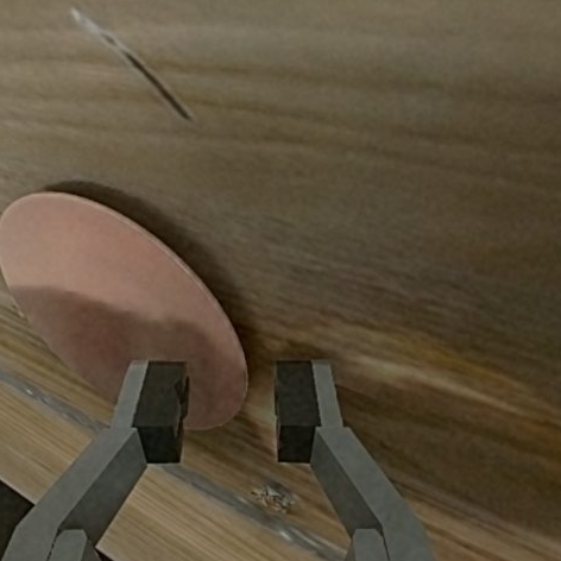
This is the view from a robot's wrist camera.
- From where this photo was taken, how far away is the spot at <233, 554> (cm)?
- 26.0 centimetres
- Which has the larger distance to the camera, the spot at <254, 519> or the spot at <342, 491>?
- the spot at <254, 519>
- Estimate depth: the pink round plate near <108, 262>. Answer in cm.
- 11.4 centimetres
- what depth is the spot at <386, 310> at
Answer in cm.
- 9.4 centimetres
